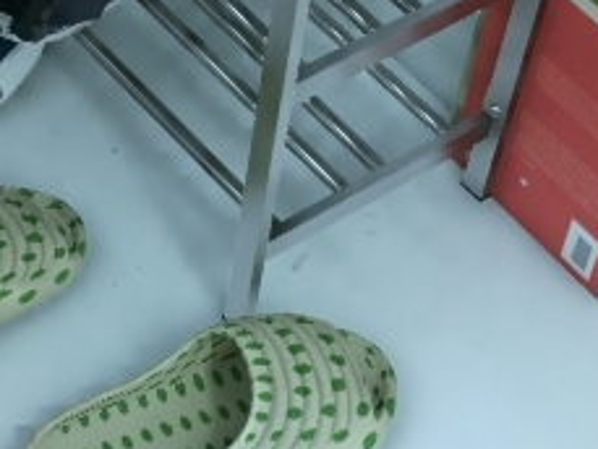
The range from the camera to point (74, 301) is one hundred twenty-four centimetres.
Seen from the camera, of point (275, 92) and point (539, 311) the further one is point (539, 311).
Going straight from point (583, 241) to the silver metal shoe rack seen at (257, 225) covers twenty-five centimetres.
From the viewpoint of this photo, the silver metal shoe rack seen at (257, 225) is one hundred fifteen centimetres away.
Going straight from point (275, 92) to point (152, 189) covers twenty-seven centimetres.
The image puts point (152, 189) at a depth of one hundred thirty-two centimetres.
